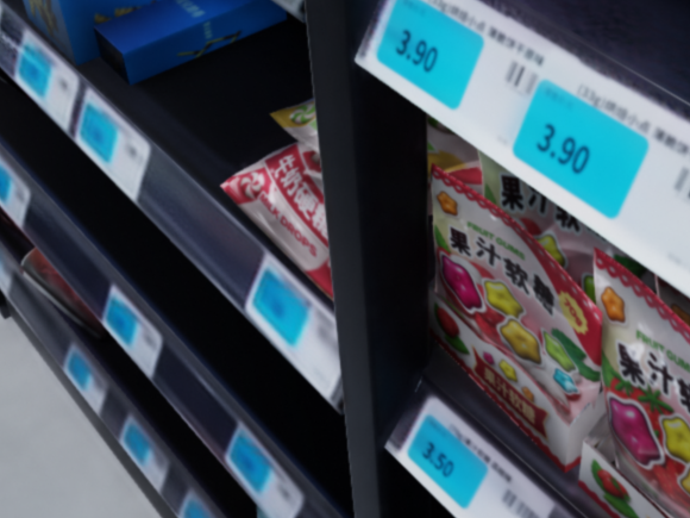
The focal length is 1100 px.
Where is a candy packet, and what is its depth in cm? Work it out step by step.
Position in the image: (540, 331)
Endpoints: (433, 212), (600, 380)
Size in the image = √((600 - 433)² + (380 - 212)²) = 237 px
True size ≈ 9.4 cm
Depth = focal length · true size / size in the image = 1100 · 9.4 / 237 = 43.6 cm
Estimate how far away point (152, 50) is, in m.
0.690
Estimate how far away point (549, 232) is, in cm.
46.4
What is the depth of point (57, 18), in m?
0.697
